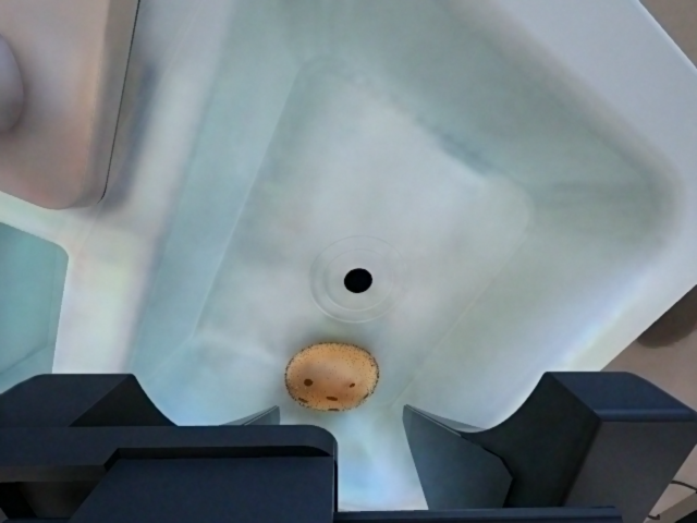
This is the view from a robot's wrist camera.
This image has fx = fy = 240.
Input: Distance of the surface at column 673, row 300 from the lens?
Output: 99 mm.
Input: For the log: distance between the surface at column 622, row 241 and the surface at column 164, row 96?
Output: 172 mm.
Input: Pick the nearer of the surface at column 59, row 182 and the orange-brown spotted oval food located at column 334, row 373.
Output: The surface at column 59, row 182.
